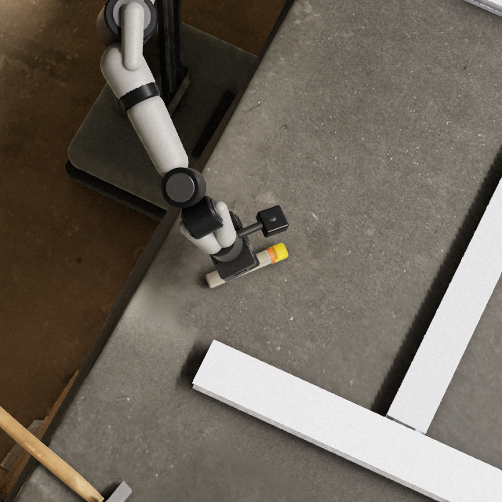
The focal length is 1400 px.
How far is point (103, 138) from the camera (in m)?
3.463
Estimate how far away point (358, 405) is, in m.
2.366
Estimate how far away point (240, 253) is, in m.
2.330
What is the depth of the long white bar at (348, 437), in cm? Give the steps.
Actual size ≈ 9.1 cm
Edge pixels: (340, 456), (362, 407)
Size in pixels = √((362 − 340)² + (456 − 407)²) = 54 px
Distance = focal length × actual size ÷ size in pixels = 1400 × 9.1 ÷ 54 = 235.9 cm
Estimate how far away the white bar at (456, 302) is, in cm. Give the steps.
Actual size ≈ 7.2 cm
Edge pixels: (443, 296), (481, 315)
Size in pixels = √((481 − 443)² + (315 − 296)²) = 42 px
Distance = focal length × actual size ÷ size in pixels = 1400 × 7.2 ÷ 42 = 240.0 cm
